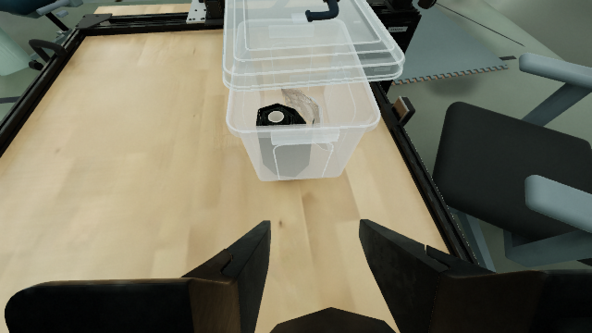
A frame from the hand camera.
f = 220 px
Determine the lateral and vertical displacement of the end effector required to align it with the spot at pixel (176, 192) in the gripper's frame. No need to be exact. Go 20cm left and 7cm down.
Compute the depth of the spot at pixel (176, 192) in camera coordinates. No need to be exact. Depth: 36cm.
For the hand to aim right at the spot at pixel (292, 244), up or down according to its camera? It's down.
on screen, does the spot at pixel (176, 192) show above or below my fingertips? In the picture, the spot at pixel (176, 192) is above the fingertips.
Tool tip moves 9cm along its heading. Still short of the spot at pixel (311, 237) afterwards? yes
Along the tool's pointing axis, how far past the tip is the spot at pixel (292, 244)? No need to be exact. Approx. 18cm.
